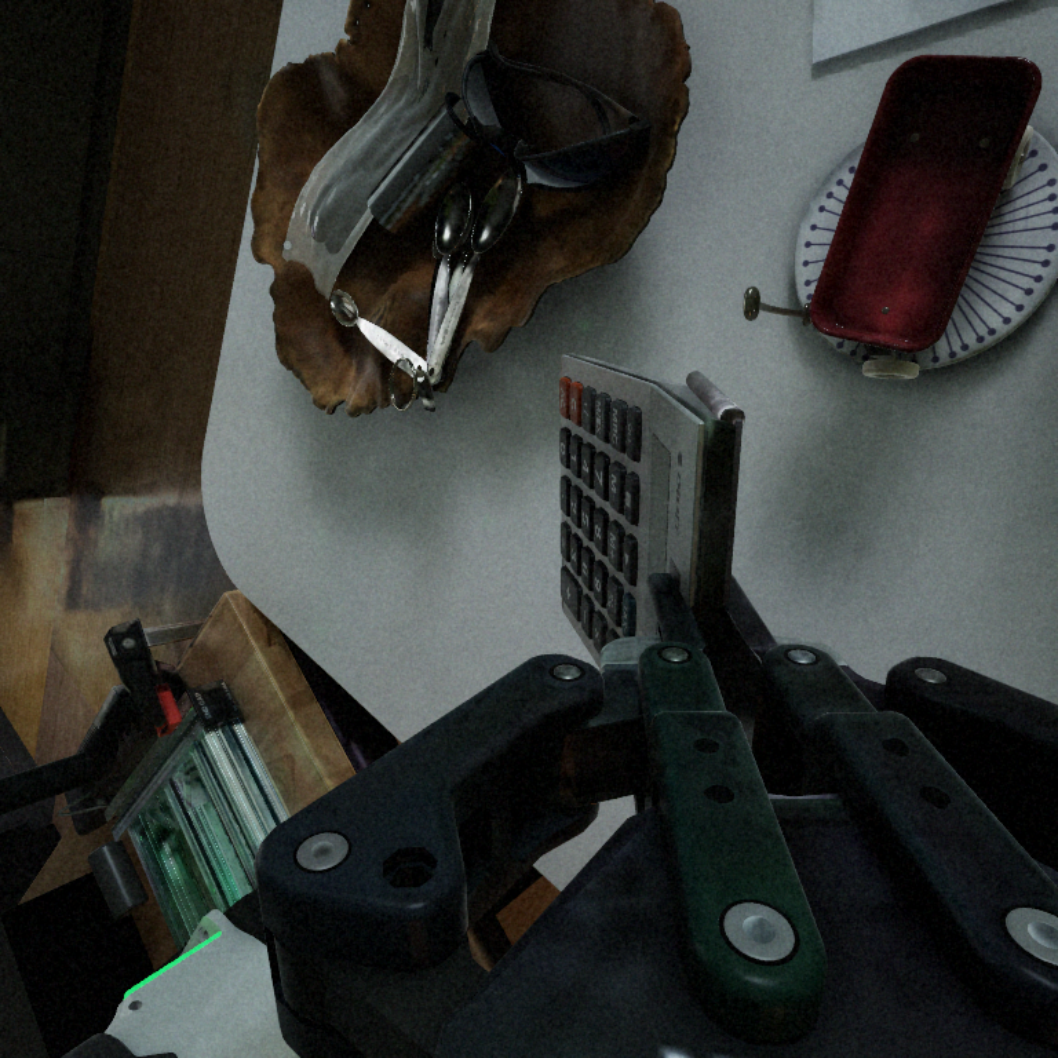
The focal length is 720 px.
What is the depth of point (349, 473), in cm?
54.0
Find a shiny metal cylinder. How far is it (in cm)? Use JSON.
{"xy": [407, 189], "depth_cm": 42.3}
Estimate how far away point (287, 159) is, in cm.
47.3
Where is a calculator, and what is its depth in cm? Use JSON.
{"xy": [630, 448], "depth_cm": 19.4}
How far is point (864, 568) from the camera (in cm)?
33.9
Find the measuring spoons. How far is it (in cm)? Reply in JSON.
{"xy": [456, 204], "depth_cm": 43.1}
